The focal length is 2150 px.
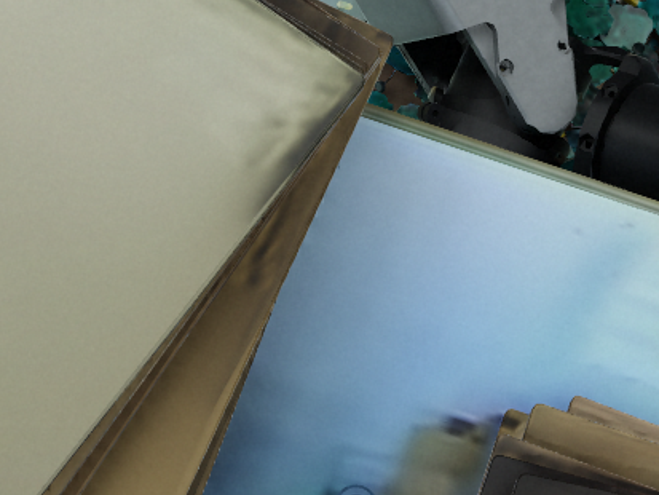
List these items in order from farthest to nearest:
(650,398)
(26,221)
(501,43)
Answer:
(501,43) > (650,398) > (26,221)

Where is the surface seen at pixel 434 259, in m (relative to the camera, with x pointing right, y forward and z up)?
(0.030, 0.616, -0.003)

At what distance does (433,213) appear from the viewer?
2.033 ft

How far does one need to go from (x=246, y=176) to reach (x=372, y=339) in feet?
0.247

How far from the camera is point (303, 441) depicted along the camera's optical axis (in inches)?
23.61

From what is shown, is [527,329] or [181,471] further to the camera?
[527,329]

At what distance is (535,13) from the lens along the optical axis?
945 mm

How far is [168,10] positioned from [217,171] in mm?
47

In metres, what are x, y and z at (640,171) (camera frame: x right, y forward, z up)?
(0.134, 0.926, 0.033)

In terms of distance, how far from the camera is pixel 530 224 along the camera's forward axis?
62.0 centimetres

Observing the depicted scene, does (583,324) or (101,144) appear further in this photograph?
(583,324)

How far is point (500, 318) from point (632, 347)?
0.038 metres

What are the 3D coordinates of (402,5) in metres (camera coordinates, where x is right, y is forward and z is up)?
(0.033, 0.961, 0.108)

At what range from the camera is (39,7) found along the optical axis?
0.569 m

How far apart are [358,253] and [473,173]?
0.041 m

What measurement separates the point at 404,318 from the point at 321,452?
0.045 m

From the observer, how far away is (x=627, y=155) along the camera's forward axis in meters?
0.928

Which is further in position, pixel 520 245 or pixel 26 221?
pixel 520 245

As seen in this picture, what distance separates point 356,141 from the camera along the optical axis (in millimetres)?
625

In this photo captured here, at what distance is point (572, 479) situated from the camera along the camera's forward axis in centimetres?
57.3

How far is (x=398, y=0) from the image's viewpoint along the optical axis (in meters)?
0.962

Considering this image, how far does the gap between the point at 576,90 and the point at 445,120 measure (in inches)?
2.46

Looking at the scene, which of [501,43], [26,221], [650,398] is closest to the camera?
[26,221]
